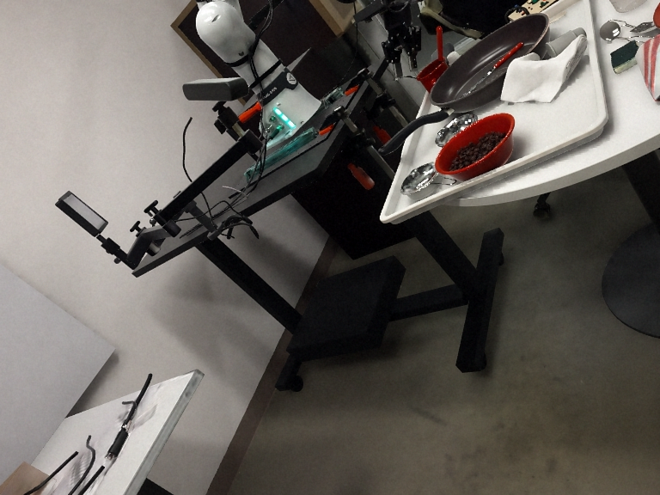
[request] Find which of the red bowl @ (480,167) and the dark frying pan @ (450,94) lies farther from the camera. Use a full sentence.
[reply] Of the red bowl @ (480,167) and the dark frying pan @ (450,94), the one sitting further away is the dark frying pan.
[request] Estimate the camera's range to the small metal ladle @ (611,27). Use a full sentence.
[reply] The camera sees the small metal ladle @ (611,27) at a depth of 0.98 m.
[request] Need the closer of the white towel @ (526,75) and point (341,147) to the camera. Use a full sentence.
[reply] For the white towel @ (526,75) versus point (341,147), closer to the camera is the white towel @ (526,75).
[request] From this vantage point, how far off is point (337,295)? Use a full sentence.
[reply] The camera's distance to point (337,295) comes out to 2.10 m.
